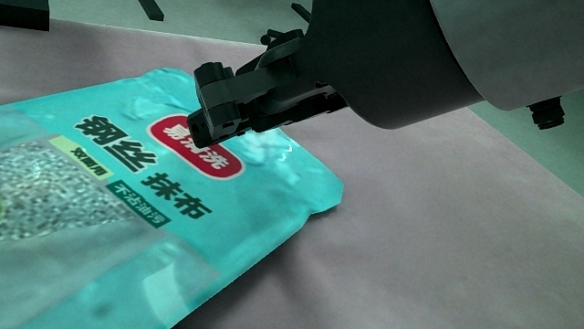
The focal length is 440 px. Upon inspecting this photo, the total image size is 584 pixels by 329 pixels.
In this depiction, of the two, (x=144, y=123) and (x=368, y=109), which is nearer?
(x=368, y=109)

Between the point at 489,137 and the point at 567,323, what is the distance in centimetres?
24.8

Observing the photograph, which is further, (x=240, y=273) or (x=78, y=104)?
(x=78, y=104)

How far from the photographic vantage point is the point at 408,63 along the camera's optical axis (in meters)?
0.149

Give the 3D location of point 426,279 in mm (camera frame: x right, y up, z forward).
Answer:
(81, -68, 262)

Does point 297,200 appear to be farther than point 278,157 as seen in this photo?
No

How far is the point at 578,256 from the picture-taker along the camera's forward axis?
0.343 metres

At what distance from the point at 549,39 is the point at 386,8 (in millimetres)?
50

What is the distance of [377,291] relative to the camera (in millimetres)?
241

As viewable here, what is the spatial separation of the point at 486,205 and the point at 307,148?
0.156 m

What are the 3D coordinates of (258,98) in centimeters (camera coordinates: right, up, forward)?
(-1.5, 3.1, 20.3)

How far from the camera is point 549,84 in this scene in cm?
13.5

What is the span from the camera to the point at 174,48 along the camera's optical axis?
15.50 inches

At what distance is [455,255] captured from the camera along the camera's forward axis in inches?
11.45

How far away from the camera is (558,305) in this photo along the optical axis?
285 mm

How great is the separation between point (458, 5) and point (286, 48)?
0.069 meters

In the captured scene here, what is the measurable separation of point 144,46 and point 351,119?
7.60 inches

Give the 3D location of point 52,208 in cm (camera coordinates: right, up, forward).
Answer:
(-10.9, -2.0, 19.9)

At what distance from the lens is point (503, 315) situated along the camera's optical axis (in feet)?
0.852

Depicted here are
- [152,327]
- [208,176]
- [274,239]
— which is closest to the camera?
[152,327]

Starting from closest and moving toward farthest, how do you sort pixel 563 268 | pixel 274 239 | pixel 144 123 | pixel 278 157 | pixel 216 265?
pixel 216 265 < pixel 274 239 < pixel 144 123 < pixel 278 157 < pixel 563 268

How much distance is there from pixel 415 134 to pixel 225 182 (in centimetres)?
23.2

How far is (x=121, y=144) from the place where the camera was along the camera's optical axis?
9.82 inches
